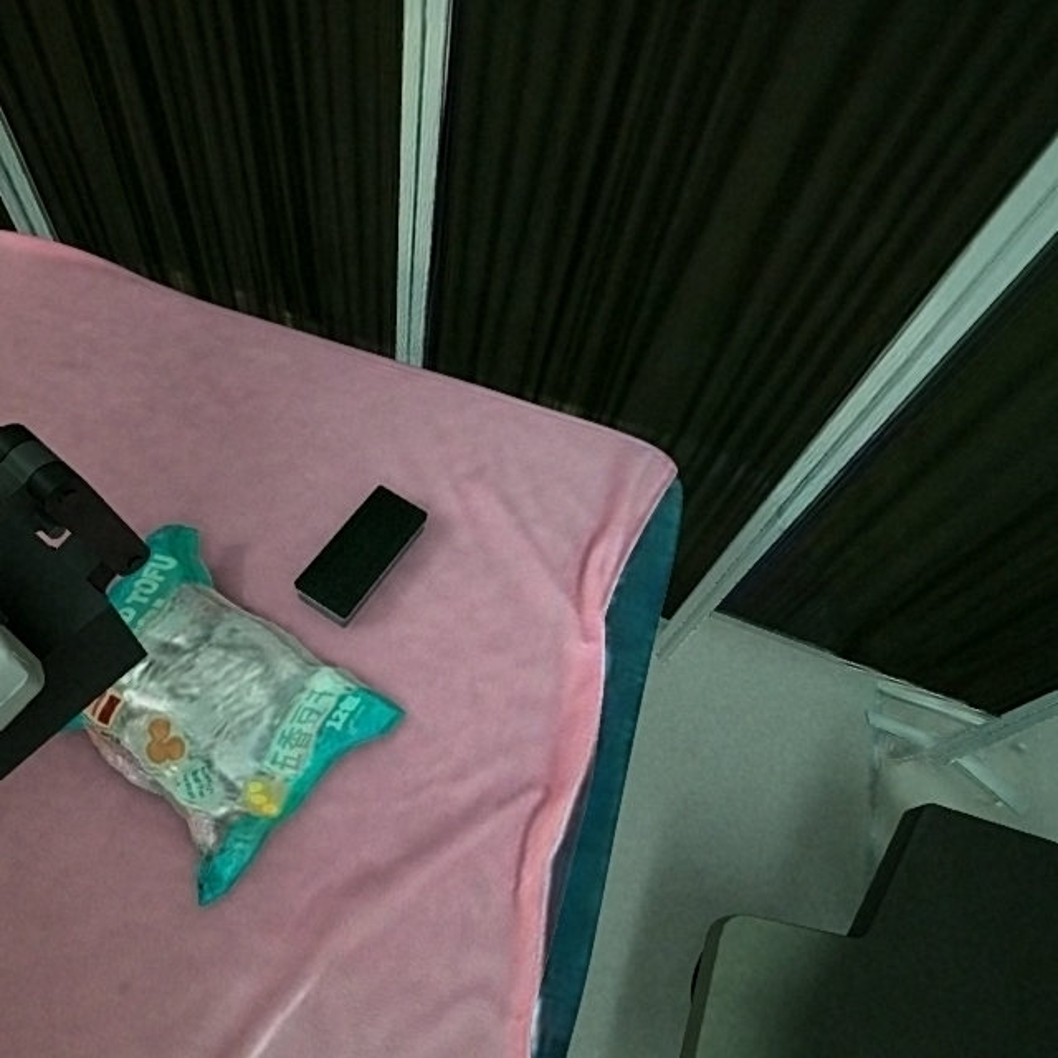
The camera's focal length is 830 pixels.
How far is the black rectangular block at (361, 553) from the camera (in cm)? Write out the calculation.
Physical size ≈ 11.4 cm
Edges: (315, 610), (405, 499)
Apparent size = sqrt((405 - 315)^2 + (610 - 499)^2) = 143 px
Distance from the camera = focal length * physical size / apparent size = 830 * 11.4 / 143 = 66.2 cm
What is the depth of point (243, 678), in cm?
58.3
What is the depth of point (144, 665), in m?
0.570
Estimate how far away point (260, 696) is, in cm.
58.0
